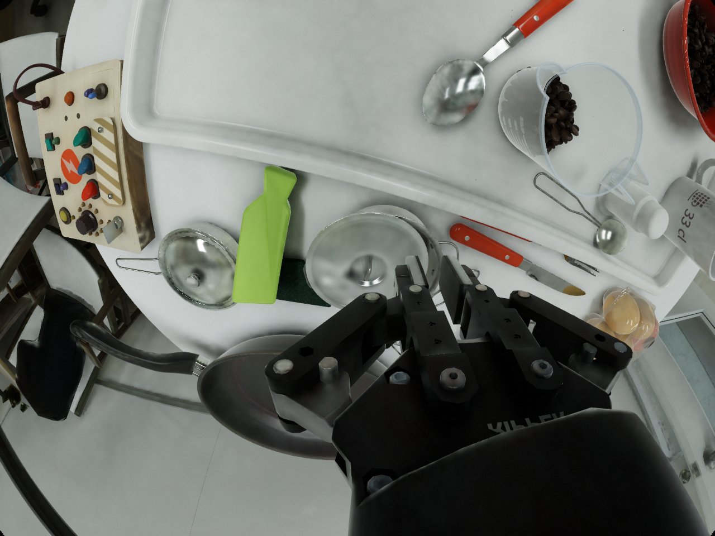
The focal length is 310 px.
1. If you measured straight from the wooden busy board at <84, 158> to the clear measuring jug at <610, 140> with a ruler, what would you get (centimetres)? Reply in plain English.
A string stretched from the wooden busy board at <84, 158> to the clear measuring jug at <610, 140> would measure 44.2 centimetres.
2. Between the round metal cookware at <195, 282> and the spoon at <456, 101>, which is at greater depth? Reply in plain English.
For the round metal cookware at <195, 282> versus the spoon at <456, 101>, the deeper object is the round metal cookware.
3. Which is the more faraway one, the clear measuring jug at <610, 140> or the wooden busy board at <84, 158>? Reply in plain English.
From the camera's viewpoint, the farther of the clear measuring jug at <610, 140> and the wooden busy board at <84, 158> is the wooden busy board.
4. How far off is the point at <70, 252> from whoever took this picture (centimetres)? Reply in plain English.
Seen from the camera, the point at <70, 252> lies at a depth of 72.1 centimetres.
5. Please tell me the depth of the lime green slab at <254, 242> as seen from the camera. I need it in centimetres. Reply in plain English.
The depth of the lime green slab at <254, 242> is 24.8 centimetres.
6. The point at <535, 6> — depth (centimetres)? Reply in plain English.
Along the camera's viewing axis, the point at <535, 6> is 13.8 centimetres out.
